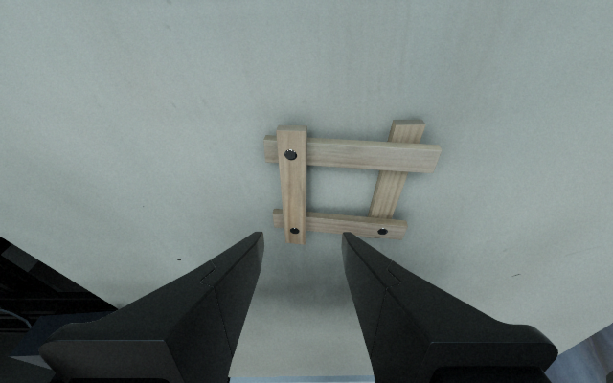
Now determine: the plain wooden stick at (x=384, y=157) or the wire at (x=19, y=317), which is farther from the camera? the wire
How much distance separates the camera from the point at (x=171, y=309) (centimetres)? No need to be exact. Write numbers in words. six centimetres
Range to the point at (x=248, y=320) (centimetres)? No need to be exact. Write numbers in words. thirty-seven centimetres
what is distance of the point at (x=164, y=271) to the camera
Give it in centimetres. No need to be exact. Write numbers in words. twenty-eight centimetres
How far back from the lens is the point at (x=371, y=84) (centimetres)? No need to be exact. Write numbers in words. fourteen centimetres
